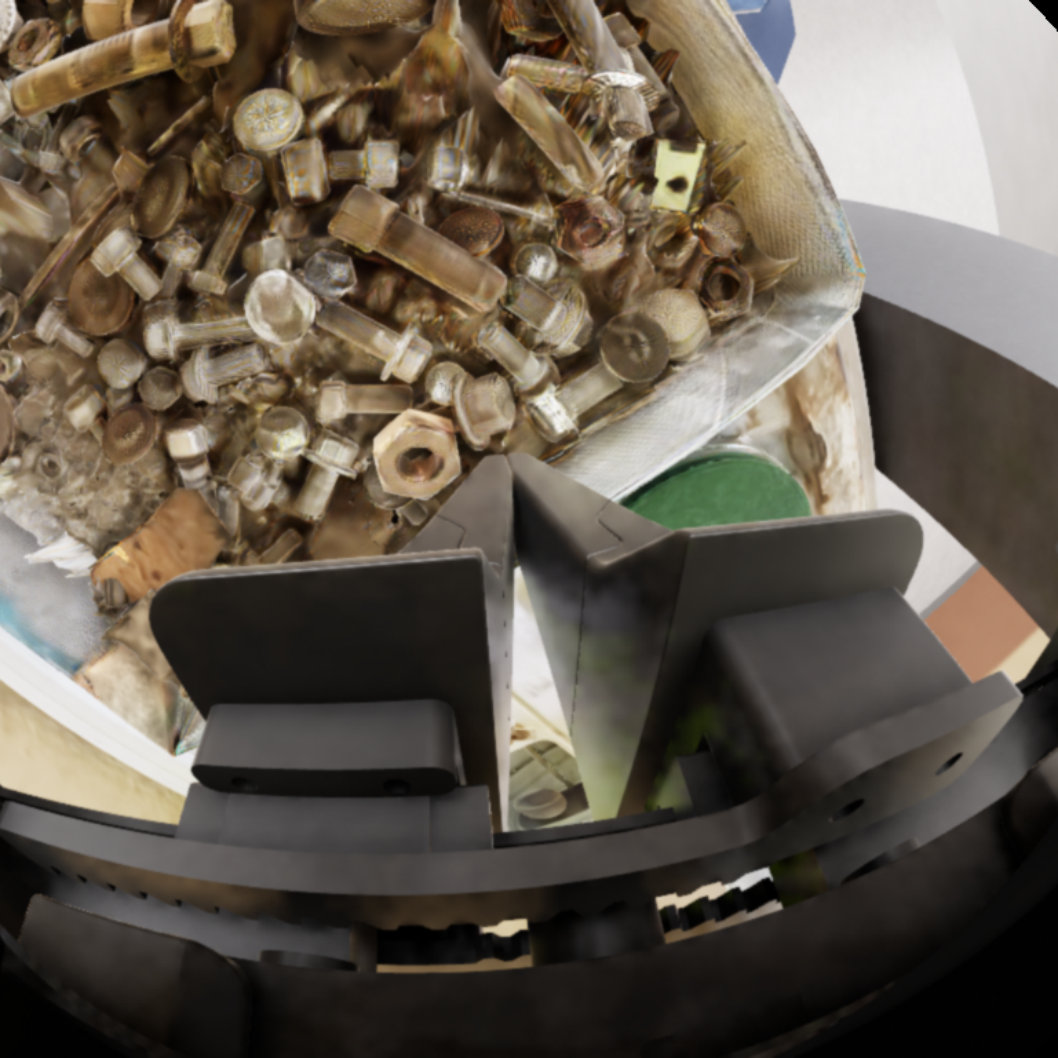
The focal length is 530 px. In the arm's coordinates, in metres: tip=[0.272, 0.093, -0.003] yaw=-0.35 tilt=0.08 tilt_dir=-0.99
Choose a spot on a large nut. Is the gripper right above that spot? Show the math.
Large nut: at (440, 475)
Where the gripper would land: (490, 435)
Offset right in the image ≈ -0.013 m
Offset up in the image ≈ -0.006 m
Image right, in the arm's axes = (cos(yaw), sin(yaw)) = (cos(-0.35), sin(-0.35)) = (0.939, -0.343)
Image up, in the arm's axes = (-sin(yaw), cos(yaw)) = (0.343, 0.939)
Move = offset right * image right + offset up * image up = -0.013 * (0.939, -0.343) + (-0.006) * (0.343, 0.939) = (-0.014, -0.001) m
Target = tip + move = (0.272, 0.093) + (-0.014, -0.001) = (0.258, 0.092) m
Distance to move = sqrt((-0.014)^2 + (-0.001)^2) = 0.014 m
Lined up (within 0.02 m)? 0.014 < 0.02, so yes
